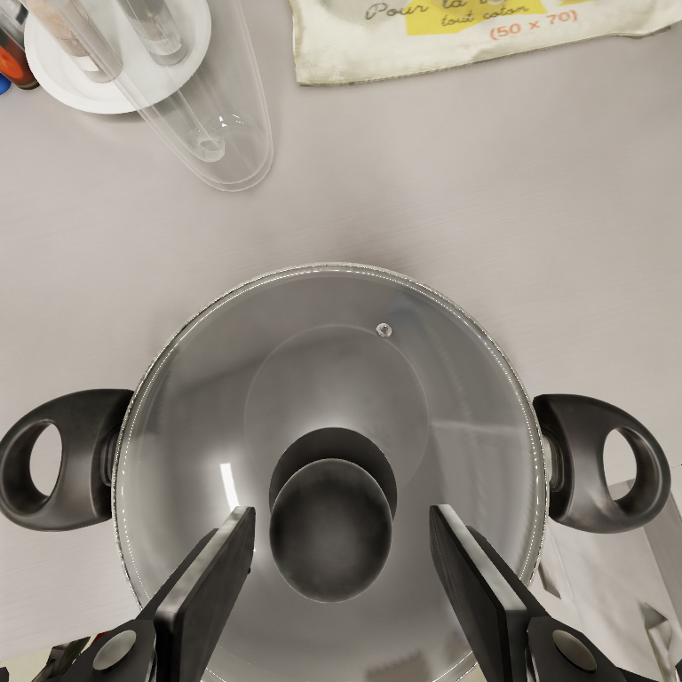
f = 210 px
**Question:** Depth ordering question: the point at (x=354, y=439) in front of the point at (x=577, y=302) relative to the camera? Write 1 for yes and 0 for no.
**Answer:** 1

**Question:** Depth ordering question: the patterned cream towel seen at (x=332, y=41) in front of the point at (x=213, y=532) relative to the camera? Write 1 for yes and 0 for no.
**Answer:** 0

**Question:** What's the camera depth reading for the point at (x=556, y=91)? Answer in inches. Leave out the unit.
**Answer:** 10.7

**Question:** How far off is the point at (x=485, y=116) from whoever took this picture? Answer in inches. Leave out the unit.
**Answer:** 10.5

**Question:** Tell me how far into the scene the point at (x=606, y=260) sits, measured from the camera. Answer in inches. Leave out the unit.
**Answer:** 9.8

